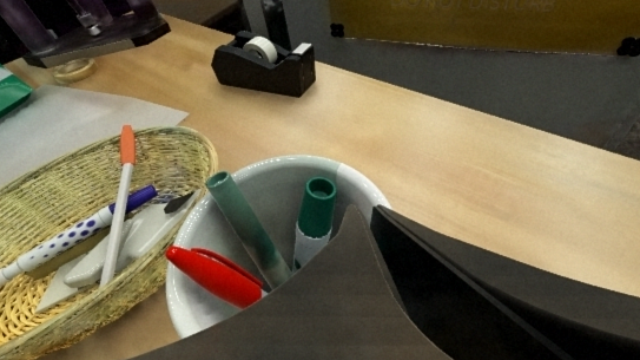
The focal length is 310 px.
claw tip to the black tape dispenser at (295,77) distance (centimeters) ... 31.5
measured fingertip distance to the polka dot marker at (55,246) (centimeters) ... 28.2
the green cylinder at (236,205) left or right of hand ... left
